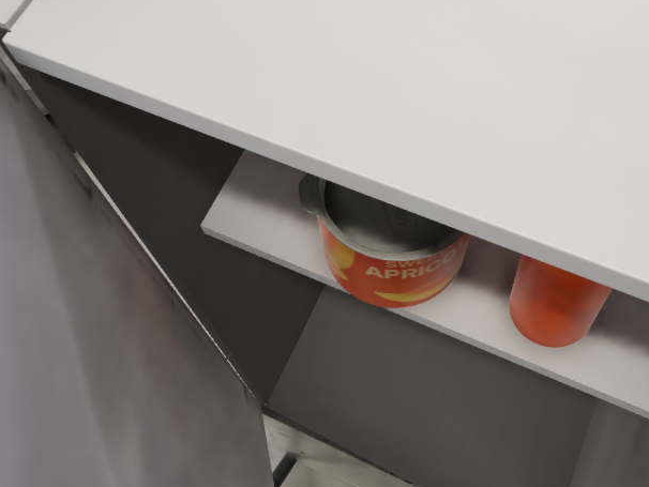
Prompt: Is the spot at pixel (287, 179) nearer the camera than the spot at pixel (403, 108), or is it the reverse?
(A) the spot at pixel (287, 179) (B) the spot at pixel (403, 108)
Response: B

Prompt: Say the depth of the spot at pixel (11, 160).
(A) 1.7in (B) 7.4in (C) 3.5in (D) 0.8in
Response: B

Prompt: Looking at this photo, what's the depth of the spot at pixel (341, 70)?
(A) 13.1in (B) 7.0in (C) 24.3in
Response: B

